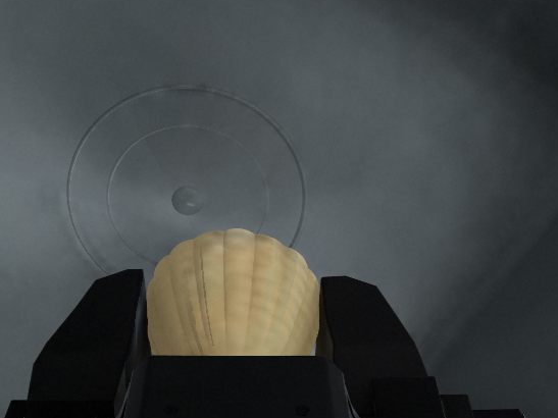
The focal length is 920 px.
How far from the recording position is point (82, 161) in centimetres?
21.8

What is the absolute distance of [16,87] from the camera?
21.0 cm

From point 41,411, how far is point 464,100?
0.395ft

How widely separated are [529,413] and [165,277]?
3.32 inches

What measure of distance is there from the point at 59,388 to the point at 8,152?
0.085m

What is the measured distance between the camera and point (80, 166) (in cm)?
21.9

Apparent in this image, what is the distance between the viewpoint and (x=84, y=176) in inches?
8.65

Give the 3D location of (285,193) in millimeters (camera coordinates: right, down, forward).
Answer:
(1, -4, 223)

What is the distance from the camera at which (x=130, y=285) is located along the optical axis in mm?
180

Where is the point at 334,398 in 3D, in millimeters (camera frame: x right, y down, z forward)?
(7, 24, 115)

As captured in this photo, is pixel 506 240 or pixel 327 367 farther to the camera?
pixel 506 240

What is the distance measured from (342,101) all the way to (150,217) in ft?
0.178

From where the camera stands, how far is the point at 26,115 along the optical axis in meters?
0.213

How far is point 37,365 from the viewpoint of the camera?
15.3 centimetres

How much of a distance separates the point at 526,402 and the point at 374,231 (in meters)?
0.054

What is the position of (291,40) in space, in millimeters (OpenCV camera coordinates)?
(3, -38, 207)

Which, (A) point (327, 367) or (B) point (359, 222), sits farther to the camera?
(B) point (359, 222)

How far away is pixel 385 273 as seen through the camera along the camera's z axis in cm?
23.4

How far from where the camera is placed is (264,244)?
0.186 m

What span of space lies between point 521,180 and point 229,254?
8.2 cm
